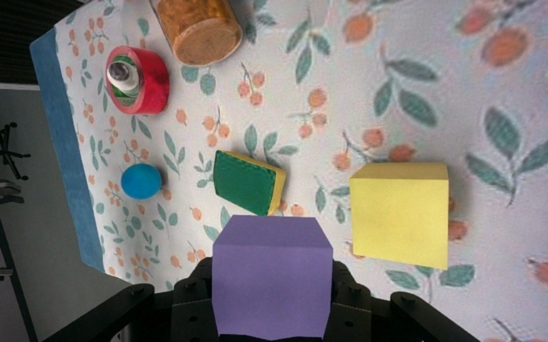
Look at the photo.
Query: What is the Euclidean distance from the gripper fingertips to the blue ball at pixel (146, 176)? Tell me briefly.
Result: 35.6 cm away.
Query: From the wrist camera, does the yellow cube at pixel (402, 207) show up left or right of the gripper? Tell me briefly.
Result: My answer: right.
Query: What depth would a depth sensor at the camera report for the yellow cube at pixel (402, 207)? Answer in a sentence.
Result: The camera is 20.3 cm from the yellow cube at pixel (402, 207).
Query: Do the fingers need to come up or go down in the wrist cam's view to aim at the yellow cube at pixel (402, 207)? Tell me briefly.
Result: Up, in the image.
